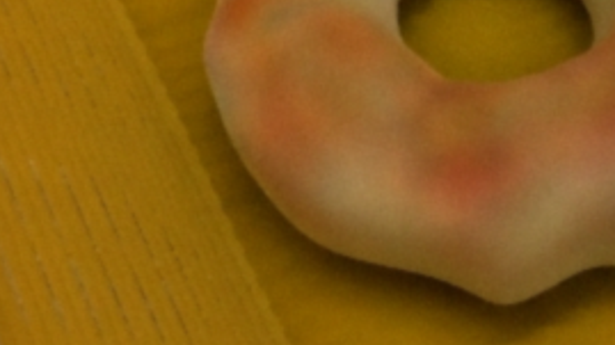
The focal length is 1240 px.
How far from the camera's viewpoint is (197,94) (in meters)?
0.246

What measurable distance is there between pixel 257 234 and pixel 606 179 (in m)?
0.067

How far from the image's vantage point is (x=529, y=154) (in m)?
0.199

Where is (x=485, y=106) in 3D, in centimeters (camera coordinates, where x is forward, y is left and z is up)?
(20.5, -3.0, 1.1)

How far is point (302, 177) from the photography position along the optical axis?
0.682ft

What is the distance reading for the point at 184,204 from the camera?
227 millimetres

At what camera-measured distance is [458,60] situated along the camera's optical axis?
0.793 ft

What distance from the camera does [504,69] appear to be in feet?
0.785

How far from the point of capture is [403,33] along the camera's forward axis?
246 millimetres

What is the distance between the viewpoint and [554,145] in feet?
0.654

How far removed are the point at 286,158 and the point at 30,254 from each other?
0.048 m

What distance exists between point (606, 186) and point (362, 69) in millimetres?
46

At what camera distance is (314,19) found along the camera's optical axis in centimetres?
22.0

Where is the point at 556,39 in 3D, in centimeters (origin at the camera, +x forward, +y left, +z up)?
(24.1, -4.9, 2.6)

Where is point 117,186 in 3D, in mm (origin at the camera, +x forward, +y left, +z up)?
(212, 32, -2)
